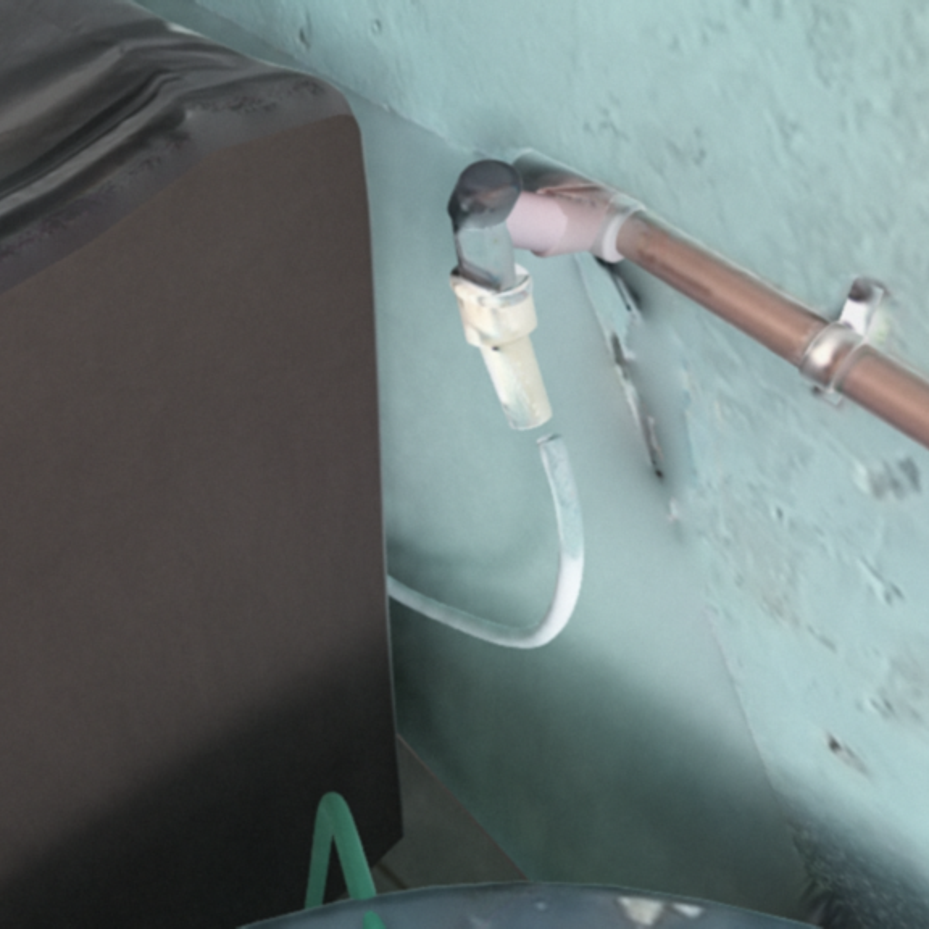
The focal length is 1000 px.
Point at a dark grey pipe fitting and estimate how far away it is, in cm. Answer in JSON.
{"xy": [474, 212], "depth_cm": 44.7}
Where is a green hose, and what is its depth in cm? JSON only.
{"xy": [350, 854], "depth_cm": 57.9}
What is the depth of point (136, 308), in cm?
46.2
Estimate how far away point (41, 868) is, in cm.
66.7
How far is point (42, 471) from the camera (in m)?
0.475
